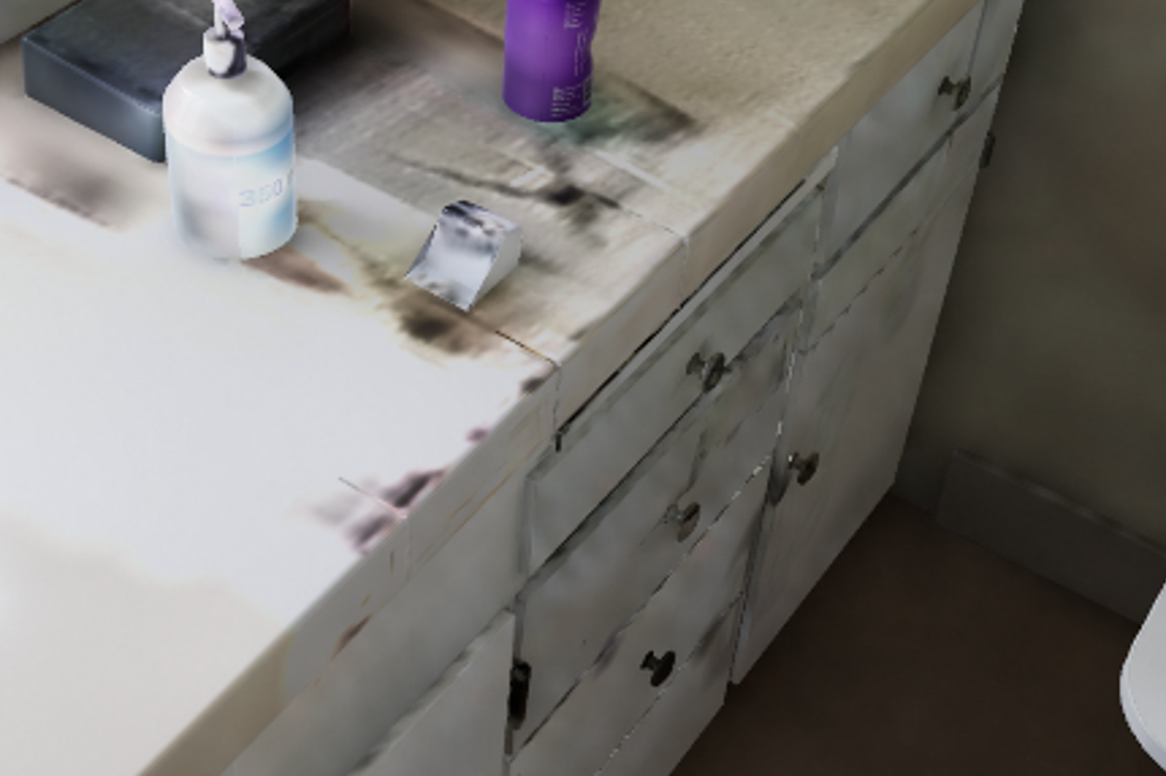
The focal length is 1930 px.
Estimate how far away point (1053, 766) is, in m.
2.190
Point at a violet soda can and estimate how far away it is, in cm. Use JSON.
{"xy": [562, 1], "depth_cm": 130.0}
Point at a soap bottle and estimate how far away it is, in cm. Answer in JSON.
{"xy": [207, 177], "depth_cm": 119.1}
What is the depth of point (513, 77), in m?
1.355
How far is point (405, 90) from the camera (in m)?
1.381
